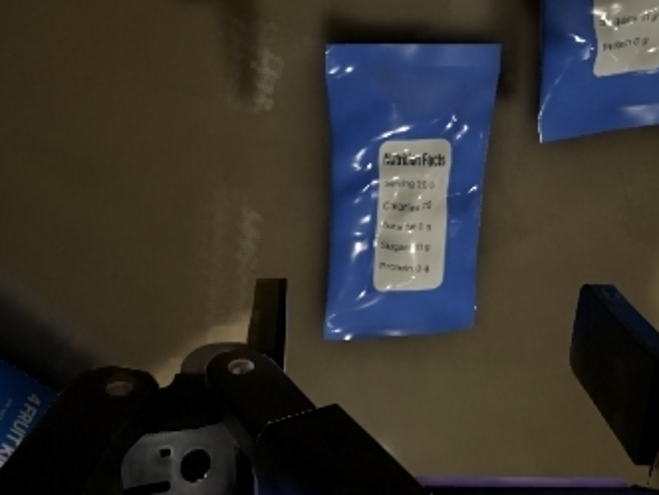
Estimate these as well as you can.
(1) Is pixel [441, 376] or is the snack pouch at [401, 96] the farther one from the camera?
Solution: Pixel [441, 376]
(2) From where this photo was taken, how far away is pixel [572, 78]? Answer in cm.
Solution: Approximately 19.8 centimetres
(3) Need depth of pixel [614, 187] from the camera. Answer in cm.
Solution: Approximately 21.8 centimetres
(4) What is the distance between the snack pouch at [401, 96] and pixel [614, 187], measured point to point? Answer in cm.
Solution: Approximately 7.6 centimetres
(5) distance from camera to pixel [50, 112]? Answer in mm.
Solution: Approximately 204 millimetres
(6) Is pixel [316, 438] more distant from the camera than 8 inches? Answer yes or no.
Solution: No
